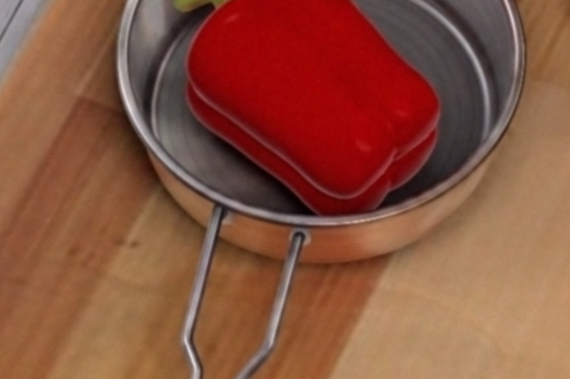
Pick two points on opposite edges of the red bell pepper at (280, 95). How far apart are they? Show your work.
Actual span ≈ 4.5 cm
Opposite edges: (228, 142), (367, 18)
Span in the image = √((367 - 228)² + (142 - 18)²) = 186 px
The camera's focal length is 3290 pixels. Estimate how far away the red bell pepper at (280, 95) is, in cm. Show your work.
Depth = focal length × actual span / span in the image = 3290 × 4.5 / 186 = 79.6 cm
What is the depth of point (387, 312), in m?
0.785
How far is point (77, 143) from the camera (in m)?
0.818
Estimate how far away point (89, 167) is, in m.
0.813
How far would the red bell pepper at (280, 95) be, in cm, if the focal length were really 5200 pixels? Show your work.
Depth = focal length × actual span / span in the image = 5200 × 4.5 / 186 = 125.8 cm
